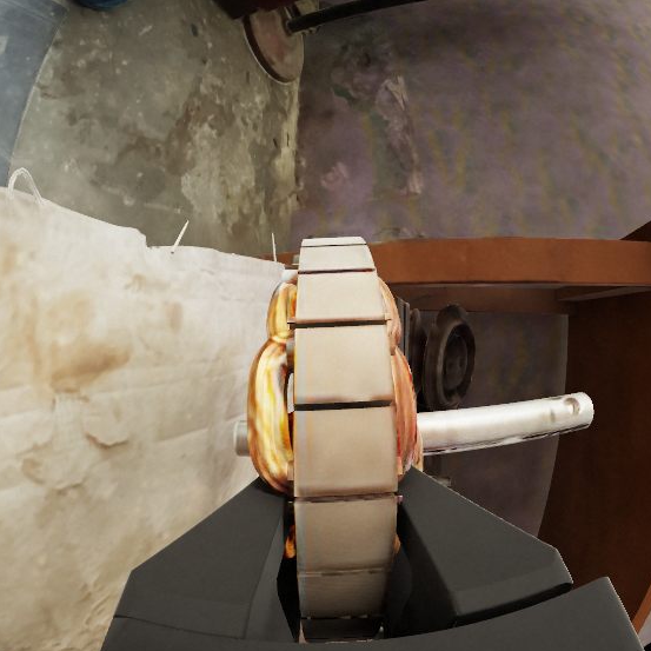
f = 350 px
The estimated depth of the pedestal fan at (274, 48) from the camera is 77.7 centimeters.
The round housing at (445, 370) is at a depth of 64.8 centimeters.
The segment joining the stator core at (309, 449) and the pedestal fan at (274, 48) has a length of 109.3 centimeters.
